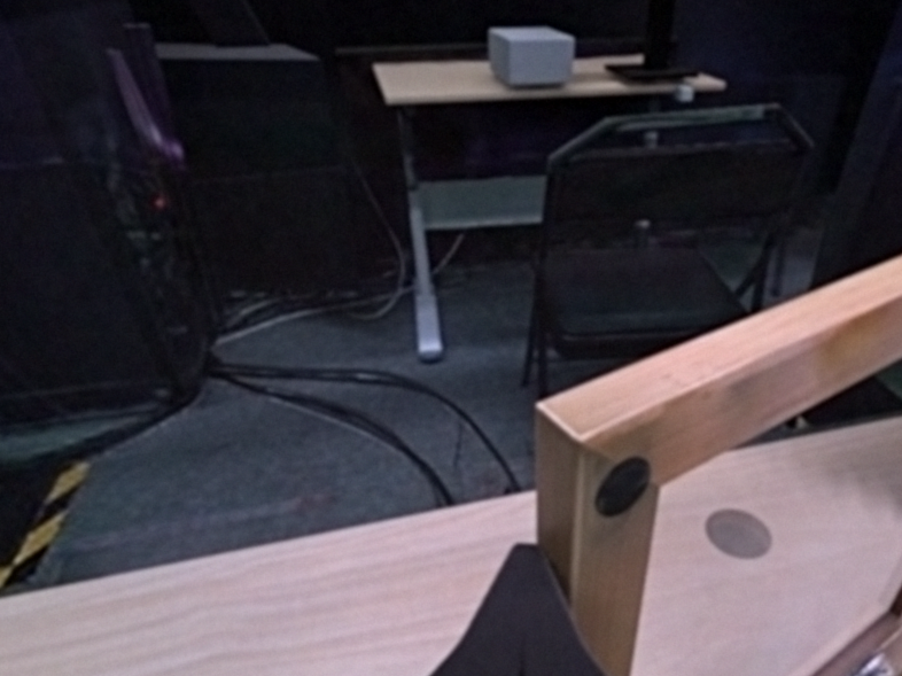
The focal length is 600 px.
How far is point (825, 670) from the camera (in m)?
0.276
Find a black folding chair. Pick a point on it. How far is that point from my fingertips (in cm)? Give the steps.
Where the fingertips would meet: pixel (526, 568), depth ≈ 10.9 cm
Black folding chair: pixel (614, 296), depth ≈ 123.9 cm
Forward = object depth − fingertip depth = 123.9 − 10.9 = 113.0 cm
Right of the fingertips ≈ 18.6 cm
Down from the fingertips ≈ -24.5 cm
Distance = √(forward² + right² + down²) = √(113.0² + 18.6² + (-24.5)²) = 117.1 cm
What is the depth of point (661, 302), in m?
1.213
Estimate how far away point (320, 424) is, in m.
1.525
